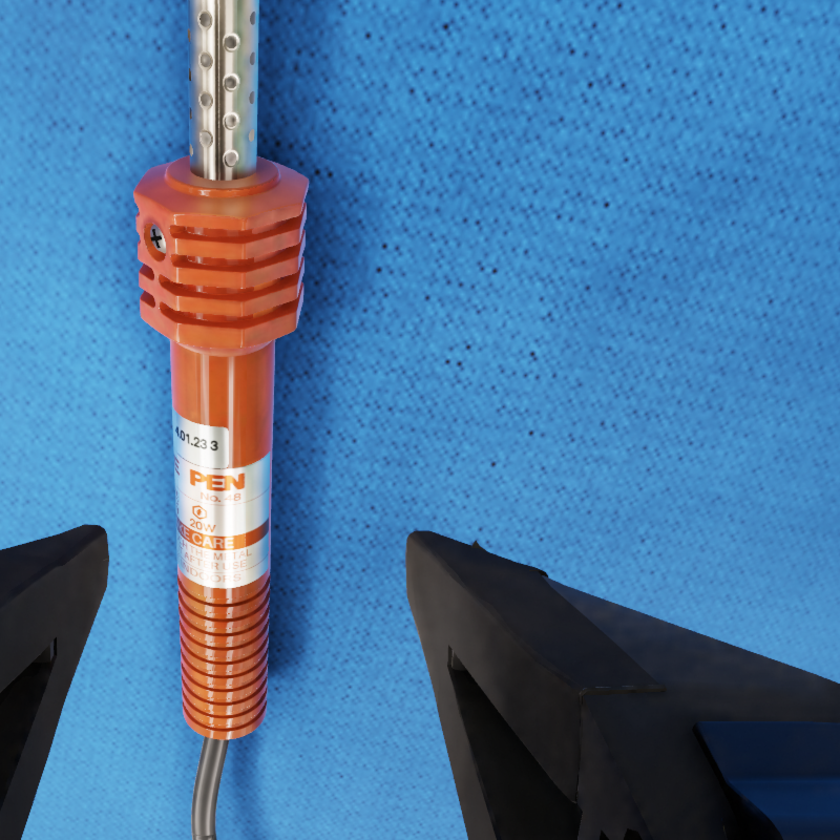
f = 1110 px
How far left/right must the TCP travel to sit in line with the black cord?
Should be 0.013 m to the left.

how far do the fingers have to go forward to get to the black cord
0.028 m forward.

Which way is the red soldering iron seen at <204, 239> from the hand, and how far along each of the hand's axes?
To get to the red soldering iron seen at <204, 239>: 0.008 m to the left, 0.041 m up and 0.014 m forward.

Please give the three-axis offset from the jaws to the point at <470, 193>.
The move is 0.034 m to the right, 0.040 m up and 0.040 m forward.

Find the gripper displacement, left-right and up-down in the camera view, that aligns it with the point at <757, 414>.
Shift 0.088 m to the right and 0.000 m up.

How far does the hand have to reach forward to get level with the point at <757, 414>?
Close to 0.041 m.

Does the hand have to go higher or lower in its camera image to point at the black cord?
Go down to aim at the black cord.

